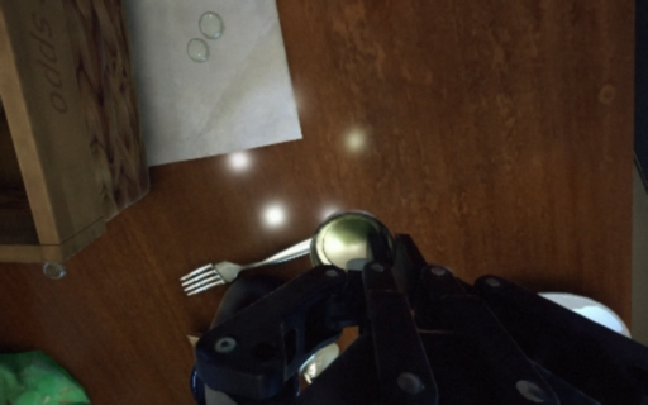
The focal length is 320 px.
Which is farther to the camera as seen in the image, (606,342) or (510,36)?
(510,36)

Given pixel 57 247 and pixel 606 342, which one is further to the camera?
pixel 57 247

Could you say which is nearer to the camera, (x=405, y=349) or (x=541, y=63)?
(x=405, y=349)

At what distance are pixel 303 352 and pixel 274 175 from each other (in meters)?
0.199

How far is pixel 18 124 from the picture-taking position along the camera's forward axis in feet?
0.501

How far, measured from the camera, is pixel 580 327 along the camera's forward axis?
3.76 inches

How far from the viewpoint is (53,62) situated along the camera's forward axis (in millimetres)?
168

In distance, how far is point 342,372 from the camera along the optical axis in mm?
78

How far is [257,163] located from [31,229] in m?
0.156

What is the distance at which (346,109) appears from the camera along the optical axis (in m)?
0.272

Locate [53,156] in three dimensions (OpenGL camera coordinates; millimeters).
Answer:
(-142, 24, -168)

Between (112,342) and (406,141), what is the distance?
1.192ft

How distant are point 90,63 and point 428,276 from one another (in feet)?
0.754

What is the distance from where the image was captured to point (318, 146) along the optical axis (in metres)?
0.281

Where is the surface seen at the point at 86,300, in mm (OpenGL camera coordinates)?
(-238, -98, -323)

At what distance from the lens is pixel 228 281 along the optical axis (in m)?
0.318

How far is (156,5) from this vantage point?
242mm
